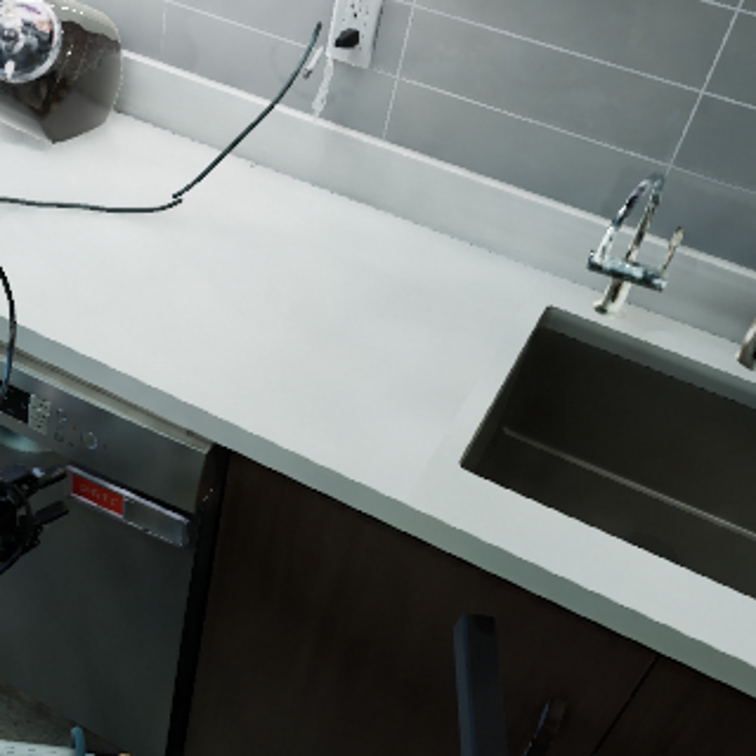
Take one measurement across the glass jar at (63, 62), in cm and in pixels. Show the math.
Real size ≈ 21.6 cm
Endpoints: (28, 134), (91, 7)
Size in pixels = √((91 − 28)² + (134 − 7)²) = 142 px
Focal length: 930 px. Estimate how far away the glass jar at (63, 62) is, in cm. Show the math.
Distance from the camera = focal length × real size / size in pixels = 930 × 21.6 / 142 = 141.5 cm
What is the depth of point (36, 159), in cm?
142.6
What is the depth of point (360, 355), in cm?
115.0
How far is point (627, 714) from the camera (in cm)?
97.6
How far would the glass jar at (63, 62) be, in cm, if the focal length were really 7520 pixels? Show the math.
Distance from the camera = focal length × real size / size in pixels = 7520 × 21.6 / 142 = 1143.9 cm
